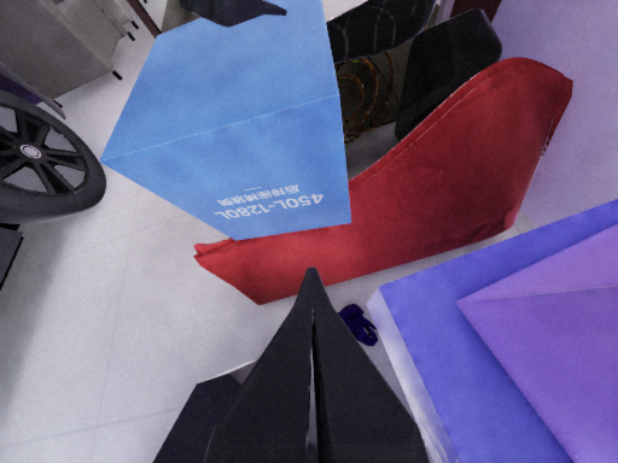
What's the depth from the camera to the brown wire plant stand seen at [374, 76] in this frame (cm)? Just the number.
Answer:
70.3
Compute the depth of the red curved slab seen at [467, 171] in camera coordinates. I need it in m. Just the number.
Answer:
0.513
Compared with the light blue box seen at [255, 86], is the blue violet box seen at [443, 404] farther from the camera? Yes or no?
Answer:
no
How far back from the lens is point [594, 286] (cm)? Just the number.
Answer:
8.6
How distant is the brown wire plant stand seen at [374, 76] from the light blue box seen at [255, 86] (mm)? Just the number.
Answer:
687
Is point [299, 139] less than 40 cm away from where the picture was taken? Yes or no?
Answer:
yes
